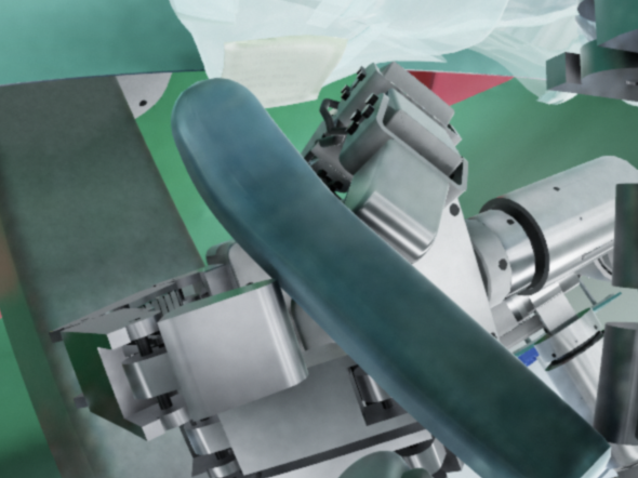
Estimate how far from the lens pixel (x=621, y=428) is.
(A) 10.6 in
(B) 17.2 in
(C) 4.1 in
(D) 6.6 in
C
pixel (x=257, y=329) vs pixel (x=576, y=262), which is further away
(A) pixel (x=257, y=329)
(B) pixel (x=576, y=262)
B
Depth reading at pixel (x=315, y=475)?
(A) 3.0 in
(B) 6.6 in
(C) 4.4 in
B
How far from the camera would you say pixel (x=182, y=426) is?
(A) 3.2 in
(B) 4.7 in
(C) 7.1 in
C
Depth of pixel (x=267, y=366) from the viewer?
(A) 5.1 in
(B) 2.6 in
A
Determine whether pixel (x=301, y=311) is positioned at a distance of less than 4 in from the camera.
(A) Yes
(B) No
B
